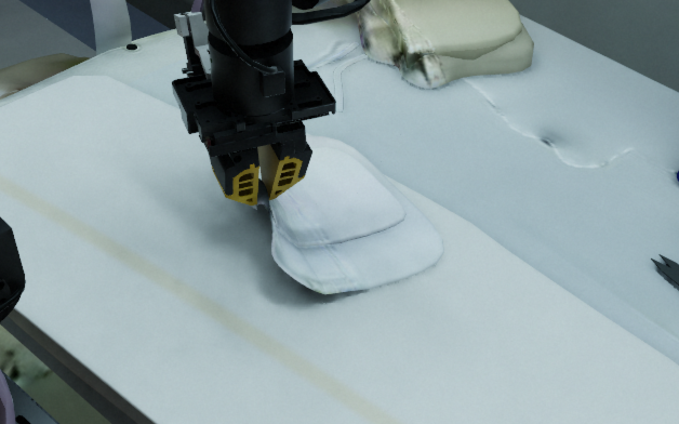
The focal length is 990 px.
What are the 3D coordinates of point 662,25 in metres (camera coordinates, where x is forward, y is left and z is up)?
(1.566, -0.507, 0.292)

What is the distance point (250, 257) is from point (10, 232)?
0.252m

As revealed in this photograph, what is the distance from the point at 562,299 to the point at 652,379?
0.099 meters

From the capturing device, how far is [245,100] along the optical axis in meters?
0.681

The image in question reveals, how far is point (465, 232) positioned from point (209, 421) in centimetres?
29.4

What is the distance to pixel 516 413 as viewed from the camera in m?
0.700

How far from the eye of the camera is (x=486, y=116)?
99.7 cm

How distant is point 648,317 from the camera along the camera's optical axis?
2.613ft

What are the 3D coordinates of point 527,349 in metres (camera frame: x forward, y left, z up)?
(0.750, -0.144, -0.105)

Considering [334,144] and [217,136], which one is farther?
[334,144]

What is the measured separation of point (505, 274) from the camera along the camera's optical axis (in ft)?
2.668

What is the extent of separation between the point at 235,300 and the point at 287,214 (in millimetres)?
88

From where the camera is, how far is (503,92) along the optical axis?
1.034m

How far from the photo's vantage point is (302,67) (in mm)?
738

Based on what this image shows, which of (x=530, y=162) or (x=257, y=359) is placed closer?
(x=257, y=359)

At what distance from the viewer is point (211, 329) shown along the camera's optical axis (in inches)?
28.97

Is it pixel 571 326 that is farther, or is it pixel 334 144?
pixel 334 144
